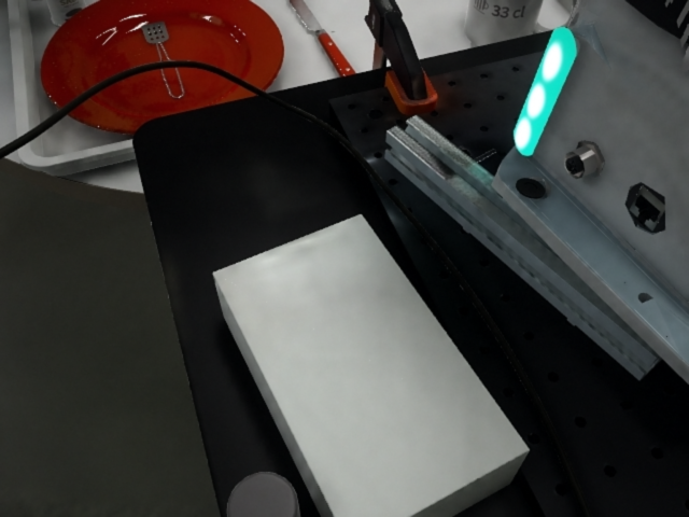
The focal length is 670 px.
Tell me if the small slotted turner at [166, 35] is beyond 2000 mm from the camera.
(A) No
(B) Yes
(A)
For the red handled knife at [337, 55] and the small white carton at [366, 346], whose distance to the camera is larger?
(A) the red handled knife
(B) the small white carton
(A)
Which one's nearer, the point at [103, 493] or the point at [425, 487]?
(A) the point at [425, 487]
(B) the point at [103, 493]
(A)
